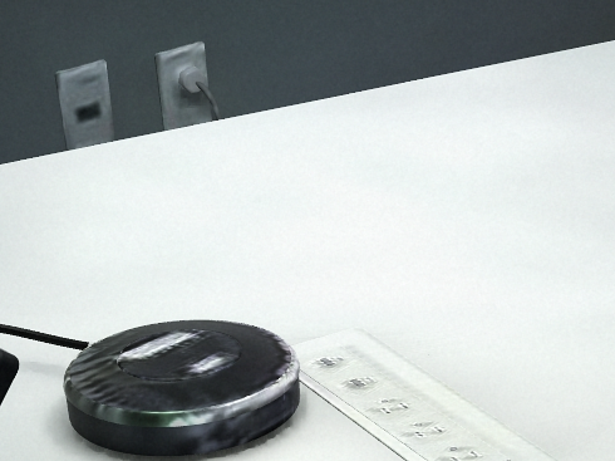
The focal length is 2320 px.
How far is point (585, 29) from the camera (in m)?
3.235
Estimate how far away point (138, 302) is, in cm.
151.6
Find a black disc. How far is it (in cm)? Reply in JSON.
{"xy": [212, 385], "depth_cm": 130.5}
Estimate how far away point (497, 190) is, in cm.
167.6
